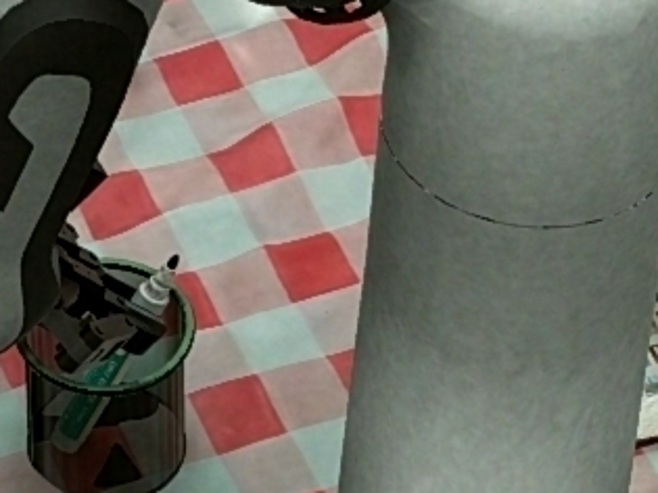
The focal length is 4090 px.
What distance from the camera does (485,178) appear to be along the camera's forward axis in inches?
56.80

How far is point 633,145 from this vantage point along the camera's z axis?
1441 mm

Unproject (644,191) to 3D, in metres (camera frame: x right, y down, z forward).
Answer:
(0.112, -0.020, 1.463)

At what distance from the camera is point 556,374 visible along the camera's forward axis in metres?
1.509

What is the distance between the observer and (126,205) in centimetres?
219.5

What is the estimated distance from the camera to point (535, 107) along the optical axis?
1.417 meters

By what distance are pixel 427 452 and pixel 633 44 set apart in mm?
199

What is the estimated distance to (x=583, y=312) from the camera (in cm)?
149.2

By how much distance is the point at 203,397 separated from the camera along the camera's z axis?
2.096 metres

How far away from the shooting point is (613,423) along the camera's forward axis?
1.538m

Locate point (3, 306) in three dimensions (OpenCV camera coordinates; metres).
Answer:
(-0.136, 0.025, 1.700)

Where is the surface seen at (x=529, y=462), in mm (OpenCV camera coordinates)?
(74, 80, 1524)

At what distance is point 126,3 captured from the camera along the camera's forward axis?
1569 mm
